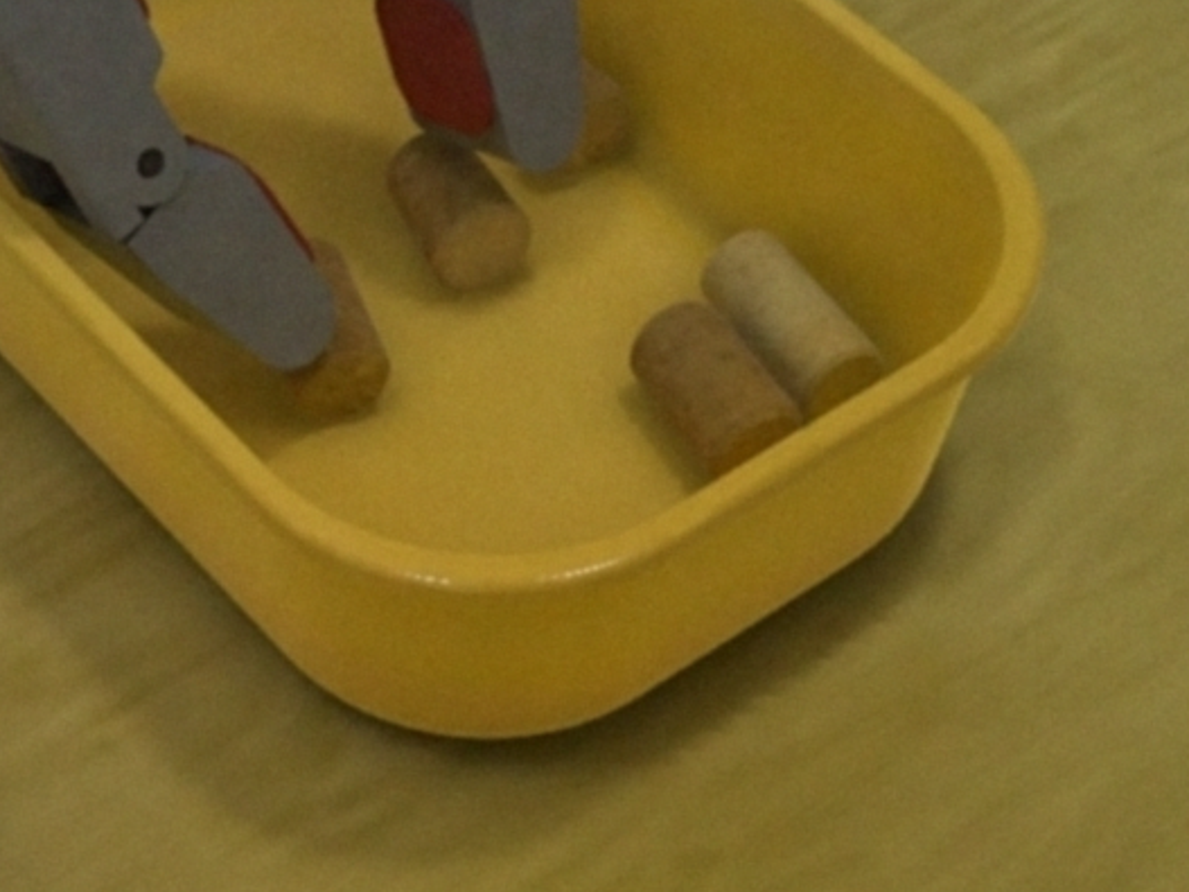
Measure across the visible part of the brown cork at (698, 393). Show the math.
Physical size ≈ 2.0 cm
Opposite edges: (667, 417), (751, 354)
Size in the image = sqrt((751 - 667)^2 + (417 - 354)^2) = 105 px
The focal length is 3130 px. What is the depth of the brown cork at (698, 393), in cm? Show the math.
Distance from the camera = focal length * physical size / size in the image = 3130 * 2.0 / 105 = 59.6 cm
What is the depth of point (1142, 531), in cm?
60.8
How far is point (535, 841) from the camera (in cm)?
55.8
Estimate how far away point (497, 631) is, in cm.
53.3
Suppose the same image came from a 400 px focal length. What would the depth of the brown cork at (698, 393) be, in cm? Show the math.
Distance from the camera = focal length * physical size / size in the image = 400 * 2.0 / 105 = 7.6 cm
